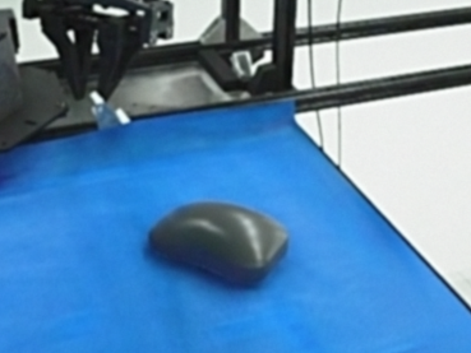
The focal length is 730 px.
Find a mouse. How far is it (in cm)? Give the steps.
Location: (180, 236)
Endpoints: (163, 216), (282, 258)
Apparent span = sqrt((282 - 163)^2 + (258 - 216)^2) = 126 px
Physical span: about 10.1 cm
Depth = focal length * physical span / apparent span = 730 * 10.1 / 126 = 58.5 cm
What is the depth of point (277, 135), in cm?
72.7
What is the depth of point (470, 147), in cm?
148.6
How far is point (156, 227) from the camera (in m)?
0.563
